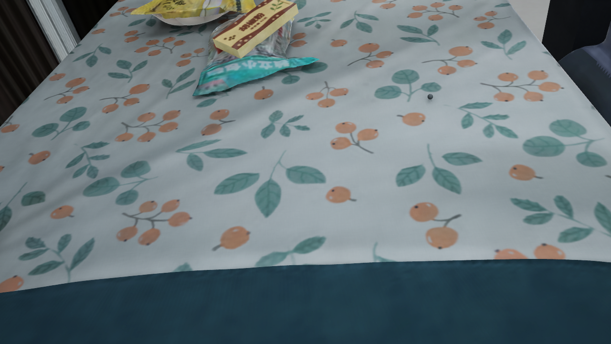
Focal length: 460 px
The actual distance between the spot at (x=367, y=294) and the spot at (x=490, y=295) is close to 8.7 centimeters.
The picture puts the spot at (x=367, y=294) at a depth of 34.0 centimeters.
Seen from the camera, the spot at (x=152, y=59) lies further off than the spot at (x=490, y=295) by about 39.0 centimeters.
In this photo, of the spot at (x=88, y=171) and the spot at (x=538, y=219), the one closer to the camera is the spot at (x=538, y=219).
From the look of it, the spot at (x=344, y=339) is 31.6 centimeters from the camera.
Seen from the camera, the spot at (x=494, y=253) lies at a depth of 35.0 centimeters.
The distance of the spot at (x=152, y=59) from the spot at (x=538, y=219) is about 59.0 centimeters.
